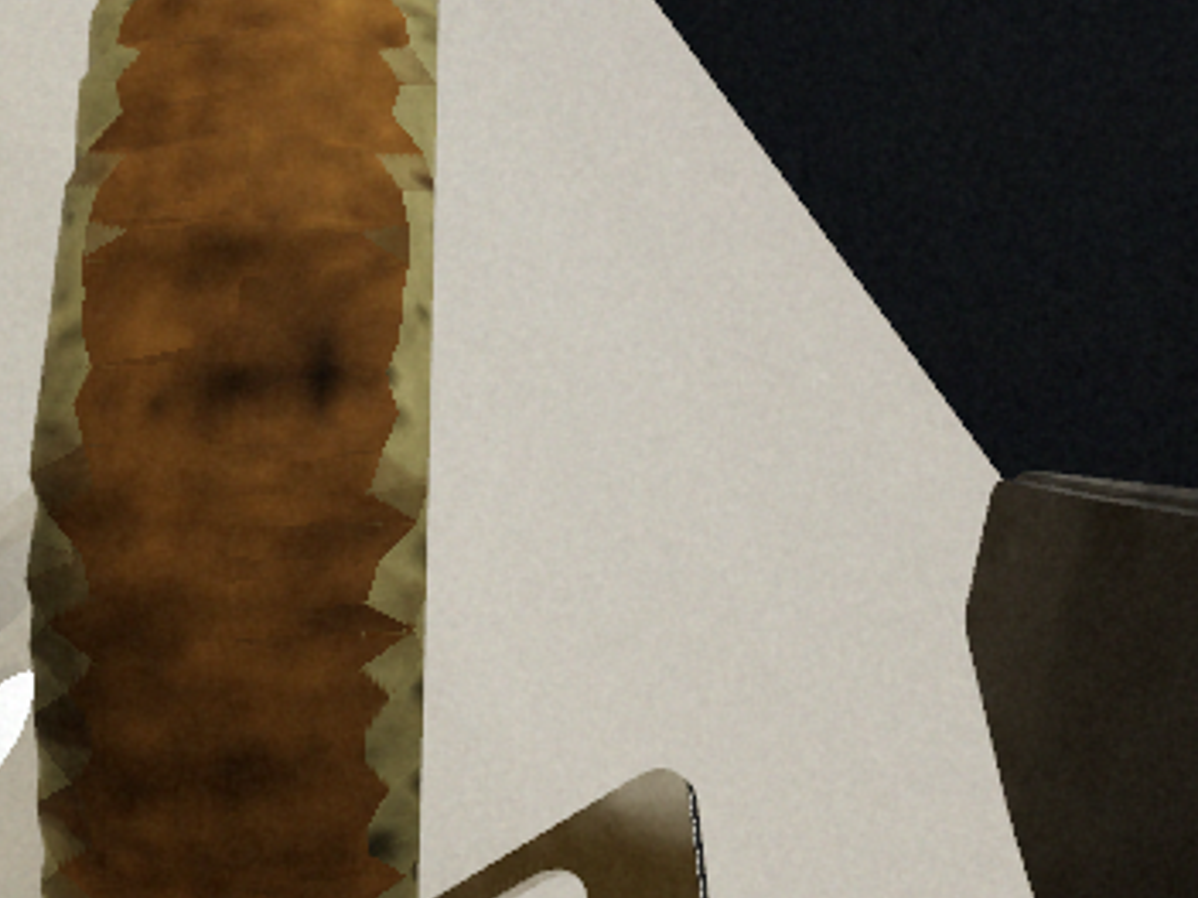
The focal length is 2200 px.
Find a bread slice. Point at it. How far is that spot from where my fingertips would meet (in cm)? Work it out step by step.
Where the fingertips would meet: at (448, 542), depth ≈ 12.1 cm
Bread slice: at (226, 264), depth ≈ 11.4 cm
Ahead = object depth - fingertip depth = 11.4 - 12.1 = -0.7 cm
Right of the fingertips ≈ -1.1 cm
Down from the fingertips ≈ -1.5 cm
Total distance = √(ahead² + right² + down²) = √((-0.7)² + (-1.1)² + (-1.5)²) = 2.0 cm
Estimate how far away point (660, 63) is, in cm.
54.9
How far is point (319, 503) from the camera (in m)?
0.111
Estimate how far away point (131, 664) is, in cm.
11.1
